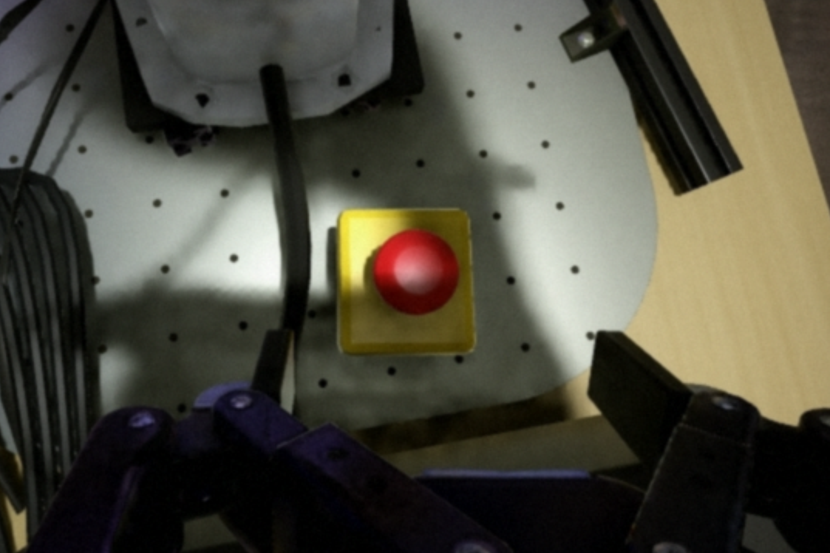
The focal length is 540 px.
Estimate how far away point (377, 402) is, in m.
0.311
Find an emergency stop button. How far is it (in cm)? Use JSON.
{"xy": [413, 294], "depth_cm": 22.8}
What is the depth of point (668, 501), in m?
0.079
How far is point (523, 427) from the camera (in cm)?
31.8
